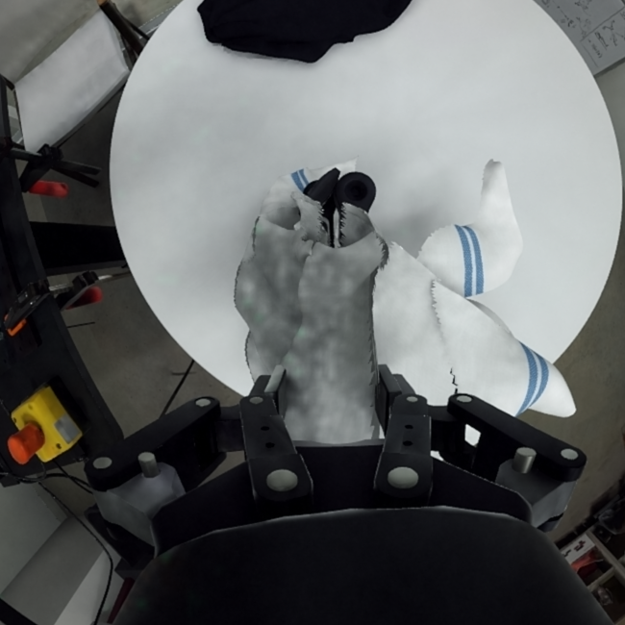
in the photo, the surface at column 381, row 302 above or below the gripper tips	Above
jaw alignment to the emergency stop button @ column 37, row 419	Left by 0.327 m / down by 0.117 m
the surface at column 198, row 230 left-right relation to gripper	Left
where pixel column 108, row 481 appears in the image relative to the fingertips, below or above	Below
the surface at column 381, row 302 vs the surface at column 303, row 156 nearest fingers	The surface at column 381, row 302
